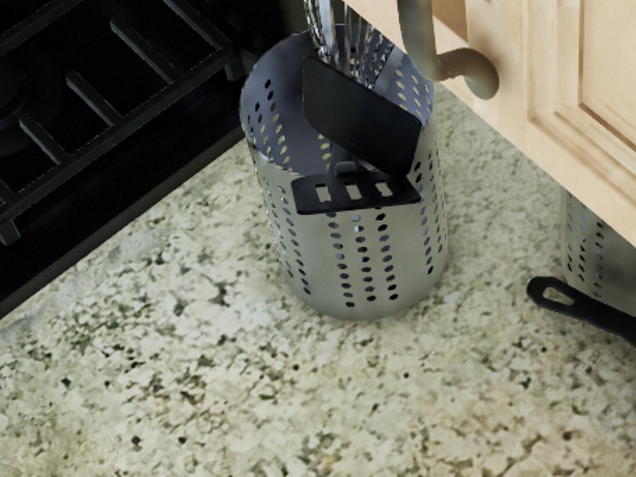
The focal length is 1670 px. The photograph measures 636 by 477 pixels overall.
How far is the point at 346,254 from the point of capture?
3.540 feet

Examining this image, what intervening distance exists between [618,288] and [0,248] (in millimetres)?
446

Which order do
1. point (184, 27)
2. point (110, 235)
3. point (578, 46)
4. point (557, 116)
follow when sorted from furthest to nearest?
1. point (184, 27)
2. point (110, 235)
3. point (557, 116)
4. point (578, 46)

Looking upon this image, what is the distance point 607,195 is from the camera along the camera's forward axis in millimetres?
554

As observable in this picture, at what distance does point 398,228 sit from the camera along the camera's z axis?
1.07m

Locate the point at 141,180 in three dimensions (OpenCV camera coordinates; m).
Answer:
(-0.129, -0.042, 1.226)

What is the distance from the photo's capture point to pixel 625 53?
1.661 feet

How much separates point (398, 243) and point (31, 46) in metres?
0.39

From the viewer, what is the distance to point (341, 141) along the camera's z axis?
0.95 meters

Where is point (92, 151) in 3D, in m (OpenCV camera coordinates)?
(-0.161, -0.062, 1.204)

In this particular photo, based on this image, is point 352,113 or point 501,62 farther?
point 352,113

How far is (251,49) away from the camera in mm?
1279

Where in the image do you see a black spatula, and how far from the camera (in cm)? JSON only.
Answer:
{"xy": [385, 126], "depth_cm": 91.0}

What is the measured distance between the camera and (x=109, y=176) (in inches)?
48.50

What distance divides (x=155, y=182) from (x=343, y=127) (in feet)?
1.05

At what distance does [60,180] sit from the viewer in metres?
1.20

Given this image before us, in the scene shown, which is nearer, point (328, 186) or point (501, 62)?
point (501, 62)

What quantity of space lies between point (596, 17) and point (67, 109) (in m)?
0.82
